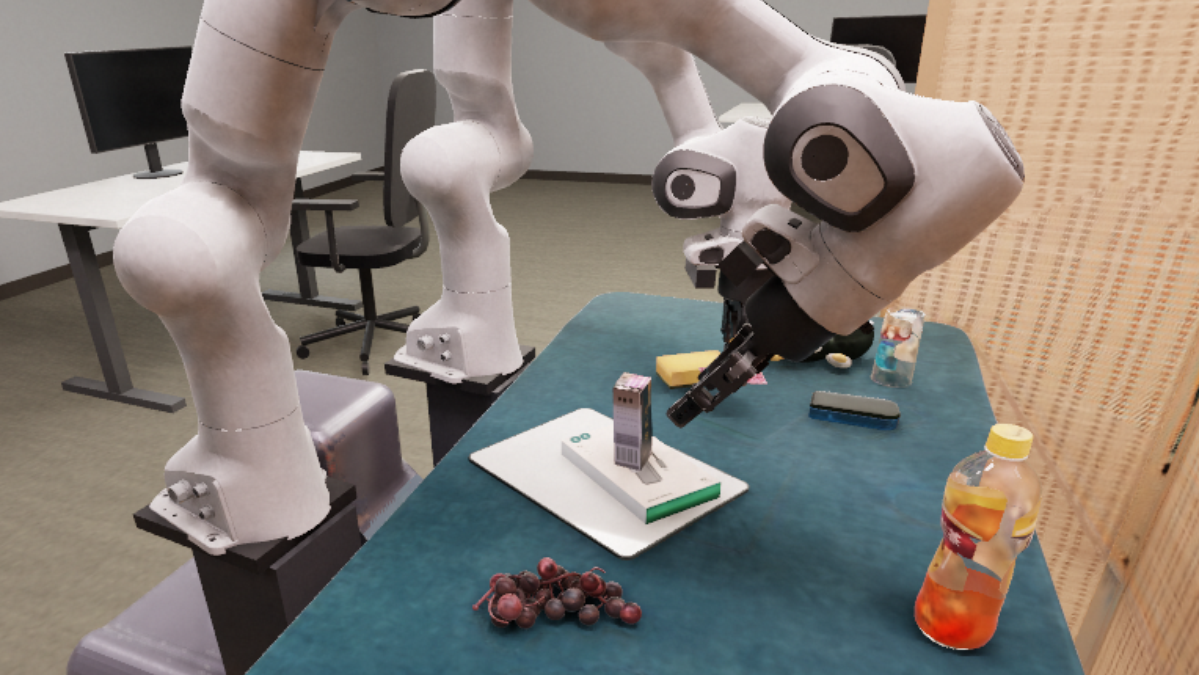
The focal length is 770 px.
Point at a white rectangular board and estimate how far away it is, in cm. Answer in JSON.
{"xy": [539, 462], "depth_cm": 102.7}
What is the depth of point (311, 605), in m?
0.796
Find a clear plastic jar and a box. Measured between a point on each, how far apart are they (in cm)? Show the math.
Clear plastic jar: pixel (903, 344), depth ≈ 116.9 cm
Box: pixel (631, 418), depth ≈ 92.9 cm
Difference in the image plane ≈ 46.4 cm
Depth difference = 116.9 − 92.9 = 24.0 cm
Distance = √(difference in the image plane² + depth difference²) = √(46.4² + 24.0²) = 52.2 cm
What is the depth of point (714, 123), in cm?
106.2
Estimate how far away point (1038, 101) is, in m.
1.235
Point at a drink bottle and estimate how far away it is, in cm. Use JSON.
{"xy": [956, 602], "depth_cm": 68.9}
